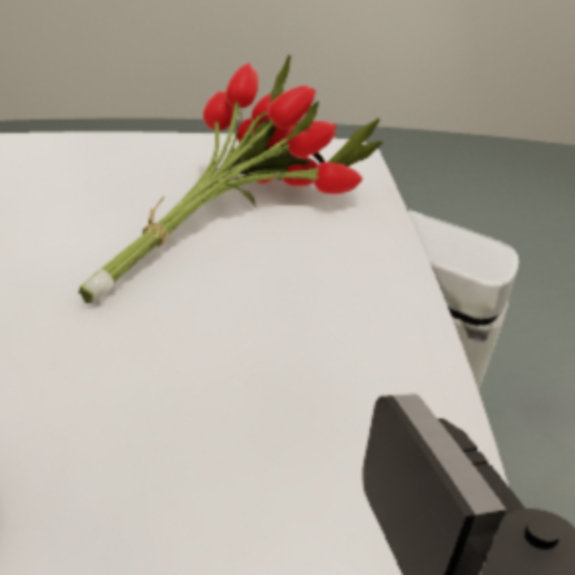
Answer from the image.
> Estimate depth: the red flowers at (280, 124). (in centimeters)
Depth: 56.2 cm.
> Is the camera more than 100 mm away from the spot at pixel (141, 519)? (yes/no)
Yes
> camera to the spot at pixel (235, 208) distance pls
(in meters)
Depth: 0.593 m.
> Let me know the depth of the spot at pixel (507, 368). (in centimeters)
Depth: 158.2 cm.
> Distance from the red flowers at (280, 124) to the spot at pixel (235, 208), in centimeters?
About 9.5 cm apart.
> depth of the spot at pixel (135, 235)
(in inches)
Close to 21.1 in.
